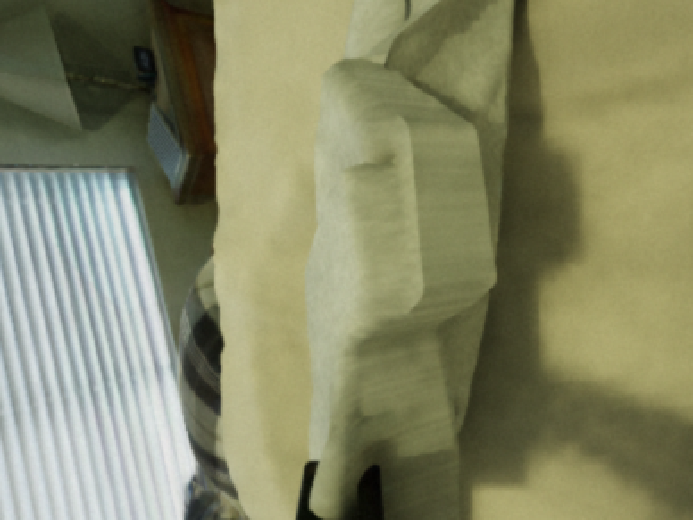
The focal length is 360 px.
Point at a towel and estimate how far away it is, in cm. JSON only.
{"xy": [415, 92], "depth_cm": 10.3}
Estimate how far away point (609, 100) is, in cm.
15.5
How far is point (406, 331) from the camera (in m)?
0.099
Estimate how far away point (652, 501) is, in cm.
14.3
